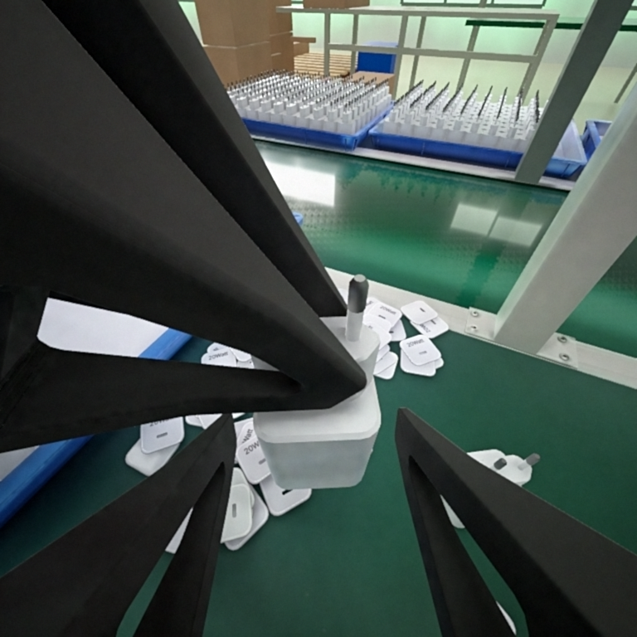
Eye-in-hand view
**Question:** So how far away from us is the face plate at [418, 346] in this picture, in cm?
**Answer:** 29.8

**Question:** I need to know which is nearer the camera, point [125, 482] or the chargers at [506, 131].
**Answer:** point [125, 482]

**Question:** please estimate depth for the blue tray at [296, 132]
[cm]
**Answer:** 68.3

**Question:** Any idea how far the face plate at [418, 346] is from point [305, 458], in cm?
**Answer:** 23.7

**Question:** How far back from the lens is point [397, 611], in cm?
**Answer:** 17.5

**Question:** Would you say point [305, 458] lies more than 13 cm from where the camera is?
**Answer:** No.

